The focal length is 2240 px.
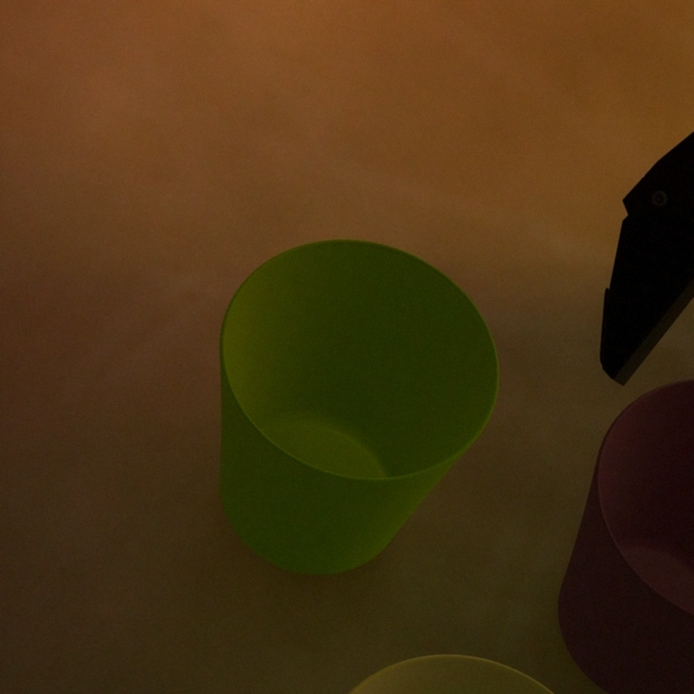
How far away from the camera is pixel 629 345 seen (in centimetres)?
62.0

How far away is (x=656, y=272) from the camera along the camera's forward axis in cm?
62.1

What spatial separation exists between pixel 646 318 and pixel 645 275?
0.47 inches

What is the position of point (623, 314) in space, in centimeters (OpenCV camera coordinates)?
(7.7, -0.9, 62.3)

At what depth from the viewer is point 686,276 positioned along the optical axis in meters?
0.619

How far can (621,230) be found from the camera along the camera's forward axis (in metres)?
0.624

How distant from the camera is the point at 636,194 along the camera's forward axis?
0.625 metres

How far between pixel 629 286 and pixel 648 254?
10 mm

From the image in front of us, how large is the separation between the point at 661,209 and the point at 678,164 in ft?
0.044

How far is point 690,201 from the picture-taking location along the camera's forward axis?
2.037 feet

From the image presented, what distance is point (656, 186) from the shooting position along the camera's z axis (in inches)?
24.54

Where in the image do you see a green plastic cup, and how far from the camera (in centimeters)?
(404, 376), 68.4 centimeters

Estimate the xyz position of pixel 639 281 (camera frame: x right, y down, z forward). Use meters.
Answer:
(0.081, -0.018, 0.623)

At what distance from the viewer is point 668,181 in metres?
0.623
